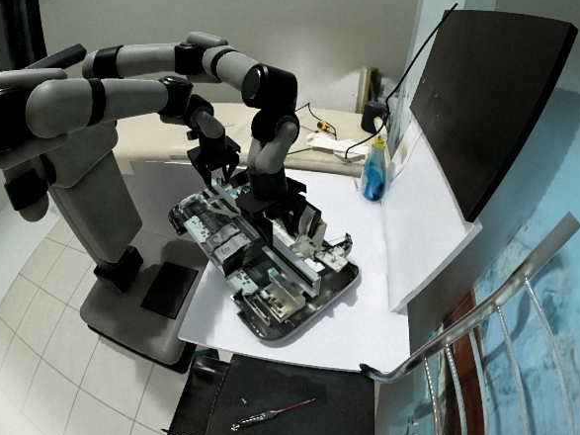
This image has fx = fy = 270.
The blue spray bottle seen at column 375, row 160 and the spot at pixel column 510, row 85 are 0.449 metres apart.
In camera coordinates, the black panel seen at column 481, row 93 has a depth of 0.297 metres.
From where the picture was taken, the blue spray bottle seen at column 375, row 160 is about 0.676 metres away.
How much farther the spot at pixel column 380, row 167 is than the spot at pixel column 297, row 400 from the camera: 0.293 metres.
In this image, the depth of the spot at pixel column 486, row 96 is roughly 0.284 metres.
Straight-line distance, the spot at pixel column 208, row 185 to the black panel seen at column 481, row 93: 0.546 metres.
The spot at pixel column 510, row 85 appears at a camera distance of 0.230 metres.
